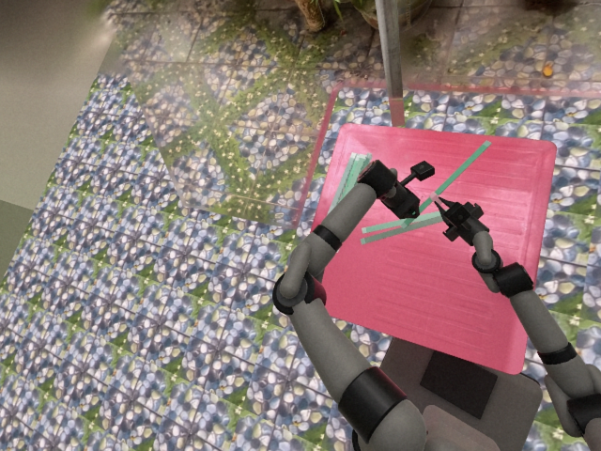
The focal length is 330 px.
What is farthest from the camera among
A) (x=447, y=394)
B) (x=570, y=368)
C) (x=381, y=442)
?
(x=447, y=394)

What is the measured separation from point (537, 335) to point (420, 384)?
56.9 centimetres

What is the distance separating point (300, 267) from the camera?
607 millimetres

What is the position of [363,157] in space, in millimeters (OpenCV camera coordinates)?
(209, -222, 1086)

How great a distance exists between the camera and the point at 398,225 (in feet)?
3.28

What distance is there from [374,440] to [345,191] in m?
0.75

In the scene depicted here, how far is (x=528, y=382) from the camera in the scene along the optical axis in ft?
3.45

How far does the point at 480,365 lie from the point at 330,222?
0.84 meters

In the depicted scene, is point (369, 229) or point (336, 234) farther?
point (369, 229)

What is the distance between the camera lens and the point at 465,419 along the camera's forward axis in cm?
107.1

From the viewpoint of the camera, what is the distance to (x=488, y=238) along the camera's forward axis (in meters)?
0.74

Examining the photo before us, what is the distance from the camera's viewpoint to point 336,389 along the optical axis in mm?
491

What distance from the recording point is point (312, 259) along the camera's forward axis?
63.2 cm

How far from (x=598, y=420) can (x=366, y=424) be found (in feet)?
1.53

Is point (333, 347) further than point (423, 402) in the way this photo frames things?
No

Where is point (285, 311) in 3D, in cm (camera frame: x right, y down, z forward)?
(-2.5, 15.4, 59.6)

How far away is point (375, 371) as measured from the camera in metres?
0.49
